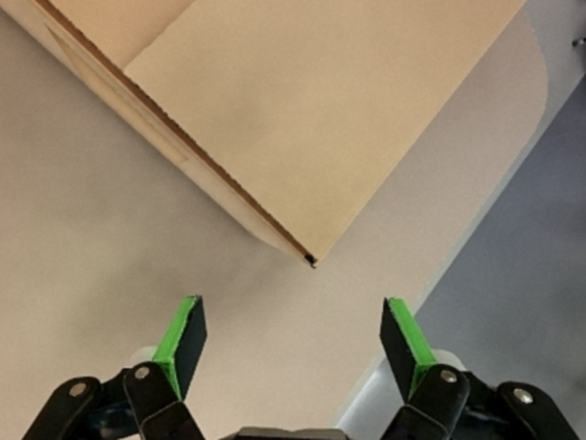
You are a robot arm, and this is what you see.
Between the spot at pixel [113, 436] and the spot at pixel [33, 102], which is nearer the lens?
spot at pixel [113, 436]

From the camera, how far is the spot at pixel [354, 138]? (in m) Number only.
0.166

Estimate depth: the spot at pixel [390, 308]. (in m) Number only.
0.137

